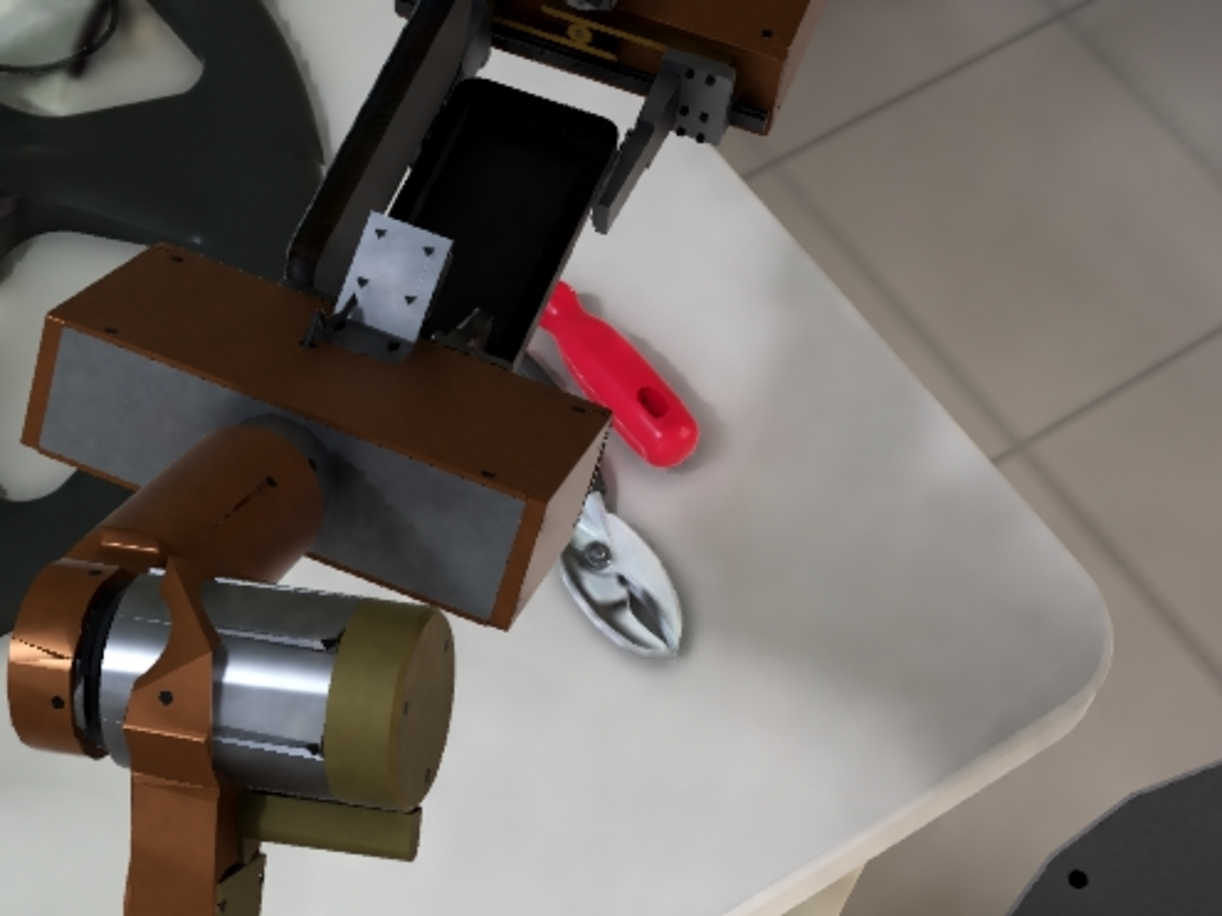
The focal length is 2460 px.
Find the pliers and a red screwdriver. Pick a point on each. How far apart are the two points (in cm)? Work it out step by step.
Pliers: at (591, 574), depth ≈ 105.9 cm
Red screwdriver: at (635, 393), depth ≈ 108.1 cm
Gap across the image ≈ 8.2 cm
Depth gap = 108.1 − 105.9 = 2.2 cm
Straight-line distance = √(gap across the image² + depth gap²) = √(8.2² + 2.2²) = 8.5 cm
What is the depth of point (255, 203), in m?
1.132
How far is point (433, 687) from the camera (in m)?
0.572
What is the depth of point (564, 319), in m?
1.107
